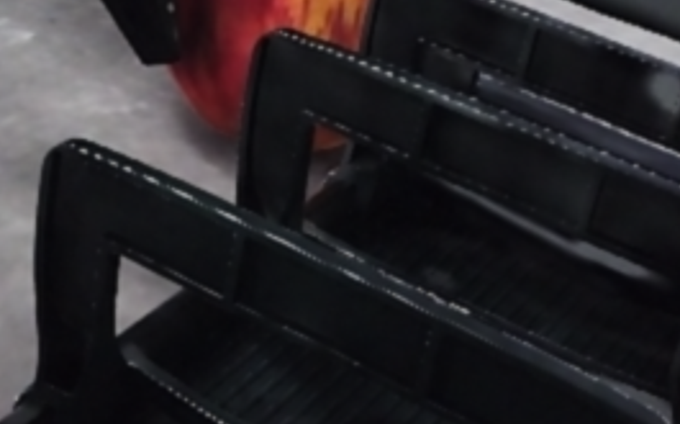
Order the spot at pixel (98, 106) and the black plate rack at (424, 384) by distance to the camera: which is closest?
the black plate rack at (424, 384)
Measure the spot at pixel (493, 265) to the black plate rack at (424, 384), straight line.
about 144 mm
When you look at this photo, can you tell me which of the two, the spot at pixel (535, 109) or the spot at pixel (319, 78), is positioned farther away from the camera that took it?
the spot at pixel (535, 109)
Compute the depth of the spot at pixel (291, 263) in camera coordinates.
about 236 mm
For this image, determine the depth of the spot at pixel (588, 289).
about 368 mm
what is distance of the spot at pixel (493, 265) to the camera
about 370 mm
